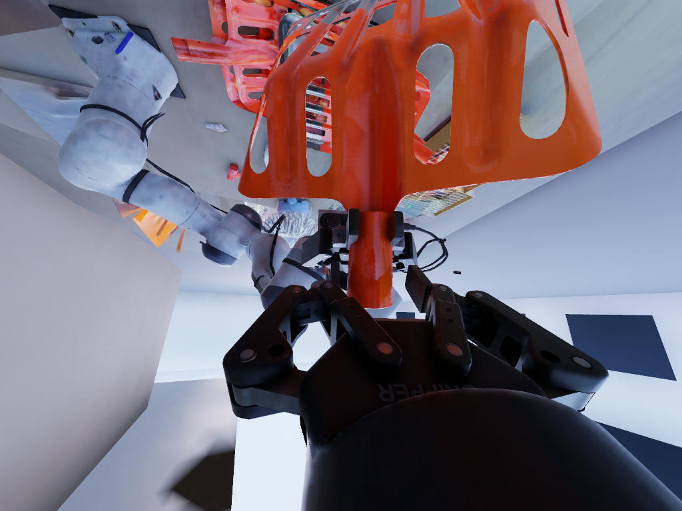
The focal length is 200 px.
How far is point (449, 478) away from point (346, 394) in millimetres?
39

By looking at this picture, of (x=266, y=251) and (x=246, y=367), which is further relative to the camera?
(x=266, y=251)

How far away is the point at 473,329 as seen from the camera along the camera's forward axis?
0.12 m

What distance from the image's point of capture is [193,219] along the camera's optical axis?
602mm

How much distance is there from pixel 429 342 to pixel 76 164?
72.3 centimetres

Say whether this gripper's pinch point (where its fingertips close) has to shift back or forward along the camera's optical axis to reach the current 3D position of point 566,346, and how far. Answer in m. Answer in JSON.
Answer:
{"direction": "back", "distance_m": 0.091}

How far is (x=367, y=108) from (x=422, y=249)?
226 millimetres

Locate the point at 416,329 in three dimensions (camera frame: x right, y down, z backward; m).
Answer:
(0.034, 0.034, -0.092)

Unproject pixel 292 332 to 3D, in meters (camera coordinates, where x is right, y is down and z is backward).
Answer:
(-0.028, 0.044, -0.116)

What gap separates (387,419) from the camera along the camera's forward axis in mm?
38

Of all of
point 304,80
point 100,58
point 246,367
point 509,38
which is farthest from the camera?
point 100,58

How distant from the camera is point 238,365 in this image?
2.68 inches

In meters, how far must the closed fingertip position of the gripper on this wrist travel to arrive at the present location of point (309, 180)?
0.10

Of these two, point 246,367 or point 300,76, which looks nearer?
point 246,367

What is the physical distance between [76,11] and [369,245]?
91.8 centimetres

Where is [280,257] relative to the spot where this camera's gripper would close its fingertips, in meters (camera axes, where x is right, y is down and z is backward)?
(-0.193, -0.008, -0.381)

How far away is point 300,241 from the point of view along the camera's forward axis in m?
0.40

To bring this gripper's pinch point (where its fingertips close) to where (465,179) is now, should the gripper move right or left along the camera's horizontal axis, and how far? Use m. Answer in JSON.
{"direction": "right", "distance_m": 0.057}

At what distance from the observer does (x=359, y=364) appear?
0.240 feet

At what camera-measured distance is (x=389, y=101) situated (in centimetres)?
15.4

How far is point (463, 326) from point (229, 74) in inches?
30.47

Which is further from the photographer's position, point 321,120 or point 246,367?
point 321,120

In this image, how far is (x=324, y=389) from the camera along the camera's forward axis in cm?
6.4

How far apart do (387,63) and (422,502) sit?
21.6 centimetres

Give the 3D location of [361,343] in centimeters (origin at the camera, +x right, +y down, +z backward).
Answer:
(0.8, 3.3, -7.6)

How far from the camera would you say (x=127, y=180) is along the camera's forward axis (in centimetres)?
51.6

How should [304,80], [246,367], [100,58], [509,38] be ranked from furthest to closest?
[100,58] > [304,80] > [509,38] > [246,367]
